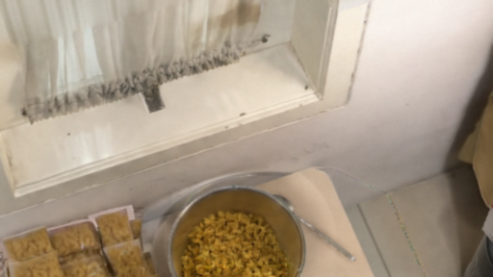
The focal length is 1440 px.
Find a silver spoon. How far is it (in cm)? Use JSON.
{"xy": [321, 234], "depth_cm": 231.0}
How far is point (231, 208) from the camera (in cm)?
226.6
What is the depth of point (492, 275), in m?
2.334
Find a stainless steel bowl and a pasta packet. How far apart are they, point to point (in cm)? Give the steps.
Stainless steel bowl: at (286, 237), depth ~ 224.9 cm
Pasta packet: at (132, 258), depth ~ 215.2 cm
Gap in the image plane ~ 23.4 cm
Depth gap = 224.9 - 215.2 = 9.7 cm
Distance = sqrt(gap in the image plane**2 + depth gap**2) = sqrt(23.4**2 + 9.7**2) = 25.3 cm
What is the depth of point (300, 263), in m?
2.173
